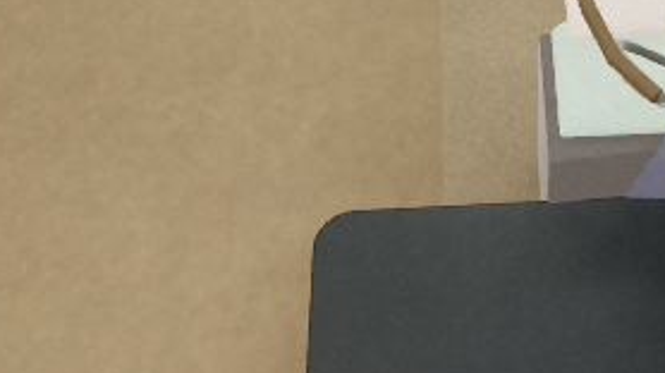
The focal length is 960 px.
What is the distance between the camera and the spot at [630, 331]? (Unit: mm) 1037
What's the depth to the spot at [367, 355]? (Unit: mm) 1083
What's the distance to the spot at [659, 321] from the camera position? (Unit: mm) 1035
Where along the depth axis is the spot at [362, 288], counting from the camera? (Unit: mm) 1122
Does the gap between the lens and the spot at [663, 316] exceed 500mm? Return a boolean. True
